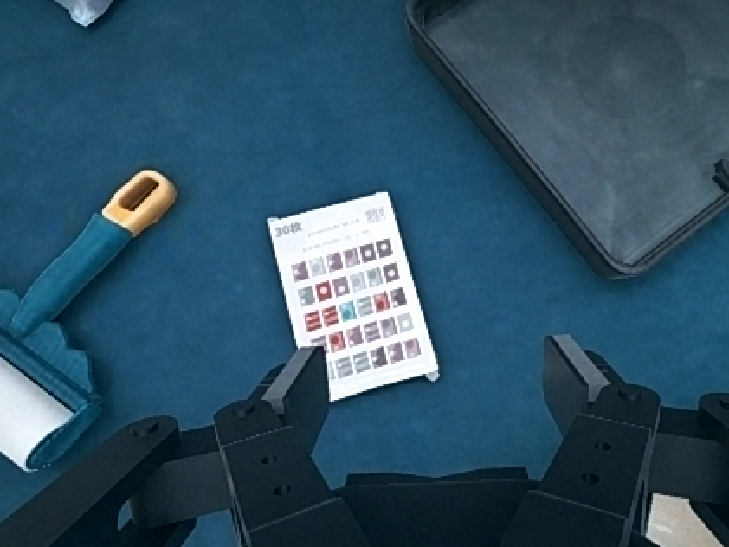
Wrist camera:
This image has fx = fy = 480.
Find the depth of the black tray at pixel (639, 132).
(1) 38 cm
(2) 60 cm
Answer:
(1) 38 cm
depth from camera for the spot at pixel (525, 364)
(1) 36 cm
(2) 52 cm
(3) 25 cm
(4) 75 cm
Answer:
(1) 36 cm
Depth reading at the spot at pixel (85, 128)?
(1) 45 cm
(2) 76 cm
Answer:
(1) 45 cm
